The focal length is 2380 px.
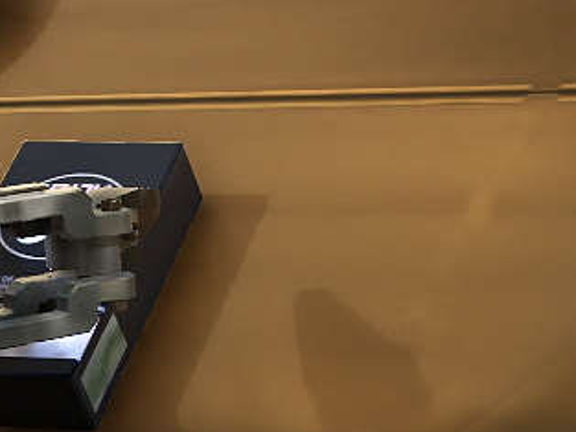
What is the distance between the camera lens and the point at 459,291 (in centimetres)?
67.5

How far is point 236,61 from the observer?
778 mm

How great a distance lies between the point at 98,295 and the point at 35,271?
3.85 inches

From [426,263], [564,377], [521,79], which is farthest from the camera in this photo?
[521,79]

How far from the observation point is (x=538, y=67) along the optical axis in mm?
737

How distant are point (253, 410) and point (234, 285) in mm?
52

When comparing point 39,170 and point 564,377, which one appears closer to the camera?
point 564,377

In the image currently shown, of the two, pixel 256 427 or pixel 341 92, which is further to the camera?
pixel 341 92

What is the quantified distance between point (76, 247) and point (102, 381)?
0.077 meters

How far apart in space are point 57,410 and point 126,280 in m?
0.084

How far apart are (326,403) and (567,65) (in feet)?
0.480

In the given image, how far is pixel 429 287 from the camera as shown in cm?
67.9

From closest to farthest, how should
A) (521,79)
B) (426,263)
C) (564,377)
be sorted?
1. (564,377)
2. (426,263)
3. (521,79)

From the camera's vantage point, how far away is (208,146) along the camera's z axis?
750 millimetres

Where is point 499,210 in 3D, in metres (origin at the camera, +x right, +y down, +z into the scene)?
(0.062, -0.002, 0.695)

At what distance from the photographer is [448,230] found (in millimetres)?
694

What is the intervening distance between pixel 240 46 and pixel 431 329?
0.511 feet

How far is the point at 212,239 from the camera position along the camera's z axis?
71.7 cm

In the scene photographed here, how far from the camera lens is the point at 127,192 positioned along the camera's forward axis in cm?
63.5

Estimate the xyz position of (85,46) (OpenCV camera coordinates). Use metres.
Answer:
(-0.069, -0.057, 0.804)

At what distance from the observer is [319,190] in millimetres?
721

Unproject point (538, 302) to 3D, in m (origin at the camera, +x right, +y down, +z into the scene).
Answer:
(0.070, 0.024, 0.664)
